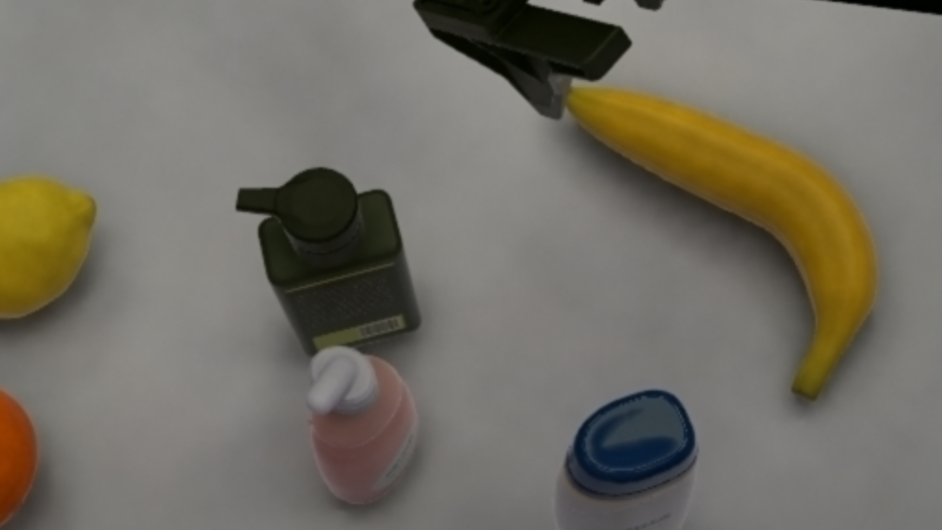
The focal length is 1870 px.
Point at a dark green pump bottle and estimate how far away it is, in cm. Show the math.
Position in the image: (333, 317)
Endpoints: (275, 292), (406, 257)
Size in the image = √((406 - 275)² + (292 - 257)²) = 136 px
Actual size ≈ 6.0 cm
Distance = focal length × actual size / size in the image = 1870 × 6.0 / 136 = 82.5 cm
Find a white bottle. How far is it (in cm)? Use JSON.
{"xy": [597, 503], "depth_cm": 70.5}
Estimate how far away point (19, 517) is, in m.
0.875
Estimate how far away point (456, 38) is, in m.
0.745
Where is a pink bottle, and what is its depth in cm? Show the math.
Position in the image: (366, 450)
Endpoints: (323, 478), (408, 390)
Size in the image = √((408 - 323)² + (478 - 390)²) = 122 px
Actual size ≈ 5.4 cm
Distance = focal length × actual size / size in the image = 1870 × 5.4 / 122 = 82.8 cm
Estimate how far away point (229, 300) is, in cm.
91.6
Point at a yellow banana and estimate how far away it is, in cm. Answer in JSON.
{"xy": [822, 242], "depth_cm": 85.7}
